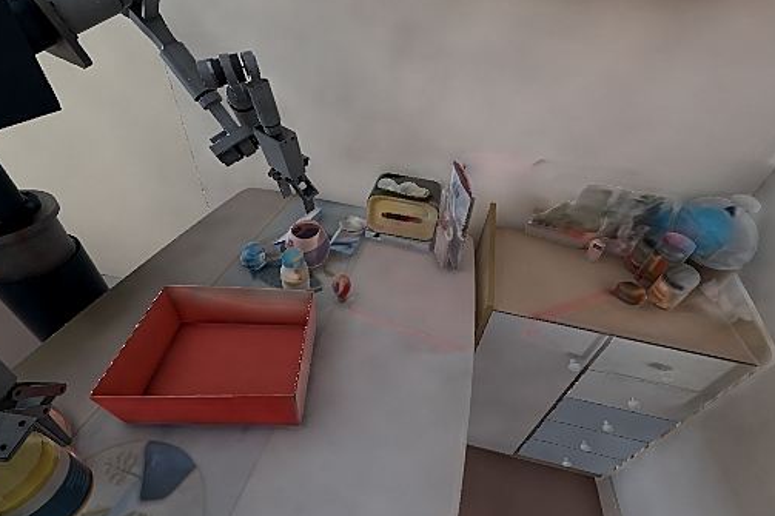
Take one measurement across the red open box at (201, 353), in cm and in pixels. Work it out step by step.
Actual span ~ 23.4 cm
Edge pixels: (200, 424), (203, 286)
Span in the image = sqrt((203 - 200)**2 + (424 - 286)**2) = 138 px
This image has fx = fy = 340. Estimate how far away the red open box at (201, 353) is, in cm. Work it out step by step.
Depth = focal length * actual span / span in the image = 340 * 23.4 / 138 = 57.7 cm
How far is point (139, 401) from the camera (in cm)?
49.0
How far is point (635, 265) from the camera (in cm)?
91.0
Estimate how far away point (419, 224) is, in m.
0.917
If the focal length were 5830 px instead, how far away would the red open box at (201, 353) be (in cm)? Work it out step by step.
Depth = focal length * actual span / span in the image = 5830 * 23.4 / 138 = 988.6 cm
